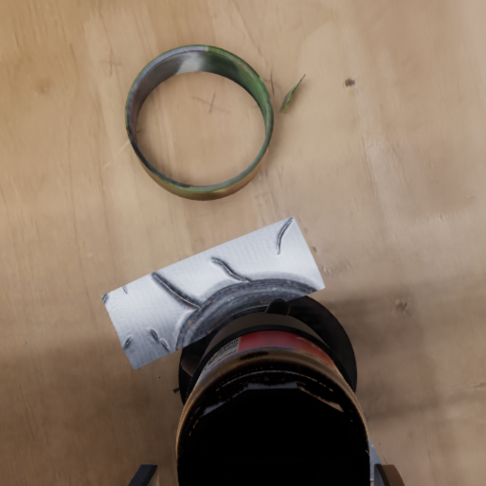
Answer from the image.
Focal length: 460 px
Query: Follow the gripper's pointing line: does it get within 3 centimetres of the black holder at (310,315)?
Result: No
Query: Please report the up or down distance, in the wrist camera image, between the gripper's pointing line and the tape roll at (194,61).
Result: Roughly 20.4 centimetres up.
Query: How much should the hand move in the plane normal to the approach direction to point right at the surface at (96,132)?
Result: The move is 10.3 centimetres left and 16.6 centimetres up.
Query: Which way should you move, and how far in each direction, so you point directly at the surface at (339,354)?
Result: About 4.2 centimetres right and 3.4 centimetres up.
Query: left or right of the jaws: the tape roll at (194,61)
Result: Left.
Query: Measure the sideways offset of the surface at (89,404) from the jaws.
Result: 10.6 centimetres left, more or less.
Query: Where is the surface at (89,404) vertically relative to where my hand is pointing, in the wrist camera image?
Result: Move 0.3 centimetres up.
